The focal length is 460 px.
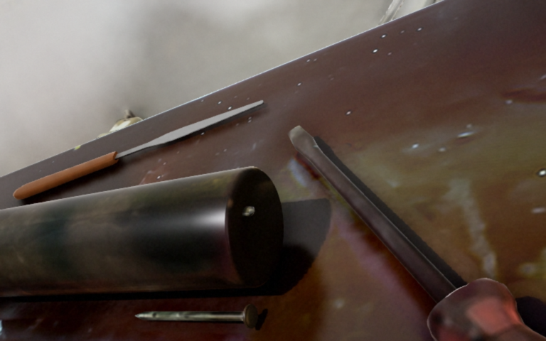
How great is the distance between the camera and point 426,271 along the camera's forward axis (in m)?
0.090

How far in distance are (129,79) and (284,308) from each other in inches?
15.97

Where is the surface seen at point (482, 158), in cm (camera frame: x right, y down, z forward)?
(5.5, -0.3, 12.1)

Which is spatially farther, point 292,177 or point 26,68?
point 26,68

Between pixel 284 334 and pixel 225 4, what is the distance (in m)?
0.346

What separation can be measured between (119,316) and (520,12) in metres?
0.172

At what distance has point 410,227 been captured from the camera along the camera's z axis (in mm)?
113

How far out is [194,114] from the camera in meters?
0.218

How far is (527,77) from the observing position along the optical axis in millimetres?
138

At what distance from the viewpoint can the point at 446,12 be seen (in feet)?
0.626

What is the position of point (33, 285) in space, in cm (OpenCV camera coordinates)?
(-7.1, 3.4, 13.5)

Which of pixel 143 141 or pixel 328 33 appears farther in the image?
pixel 328 33

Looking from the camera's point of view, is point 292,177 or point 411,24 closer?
point 292,177

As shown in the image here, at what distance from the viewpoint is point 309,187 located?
0.141m

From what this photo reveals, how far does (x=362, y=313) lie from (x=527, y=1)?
140 mm

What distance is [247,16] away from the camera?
1.312 feet

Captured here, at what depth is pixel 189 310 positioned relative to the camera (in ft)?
0.403

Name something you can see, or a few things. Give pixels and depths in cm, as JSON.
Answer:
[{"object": "large knife", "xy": [206, 219], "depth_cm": 10.3}, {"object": "long metal fastener", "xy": [246, 317], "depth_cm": 10.7}, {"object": "red handled screwdriver", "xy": [501, 322], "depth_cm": 7.3}]
